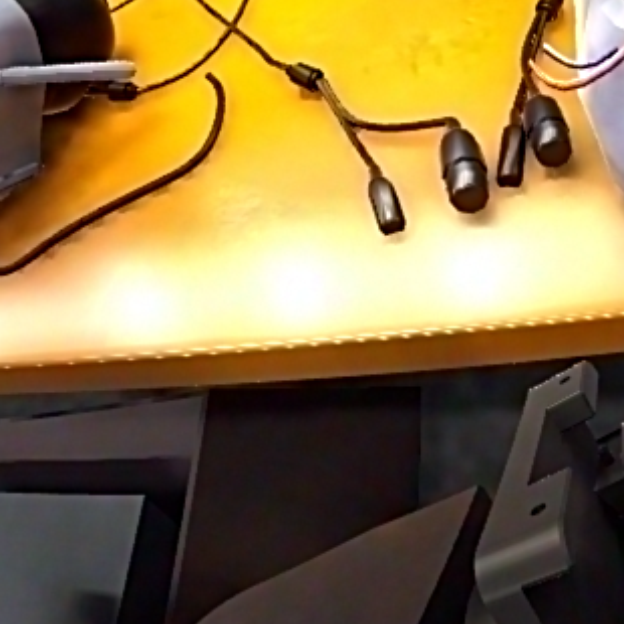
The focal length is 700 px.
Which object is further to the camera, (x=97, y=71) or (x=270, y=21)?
(x=270, y=21)

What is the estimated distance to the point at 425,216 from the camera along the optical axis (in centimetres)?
30.4

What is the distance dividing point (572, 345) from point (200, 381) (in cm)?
16.1

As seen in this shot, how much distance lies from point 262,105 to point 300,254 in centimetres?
12.2

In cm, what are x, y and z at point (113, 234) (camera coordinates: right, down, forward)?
(-10.4, -4.1, 35.5)

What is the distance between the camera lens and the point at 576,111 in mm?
318

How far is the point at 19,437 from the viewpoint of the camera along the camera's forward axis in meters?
0.695

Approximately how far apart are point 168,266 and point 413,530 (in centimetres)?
21.6

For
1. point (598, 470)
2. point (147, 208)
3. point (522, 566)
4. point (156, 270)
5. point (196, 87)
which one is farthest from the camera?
point (196, 87)

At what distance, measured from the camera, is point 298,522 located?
0.550 meters

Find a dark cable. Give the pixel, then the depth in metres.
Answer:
(385, 222), 0.298 metres

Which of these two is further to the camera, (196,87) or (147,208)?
(196,87)

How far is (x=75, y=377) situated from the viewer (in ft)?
1.045

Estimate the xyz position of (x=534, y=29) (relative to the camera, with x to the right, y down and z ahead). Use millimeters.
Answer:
(127, -151, 351)

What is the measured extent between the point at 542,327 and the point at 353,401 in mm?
377

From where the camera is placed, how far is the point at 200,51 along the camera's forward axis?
0.448 meters

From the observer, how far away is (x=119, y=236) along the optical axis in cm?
35.3

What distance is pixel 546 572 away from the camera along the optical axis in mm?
82
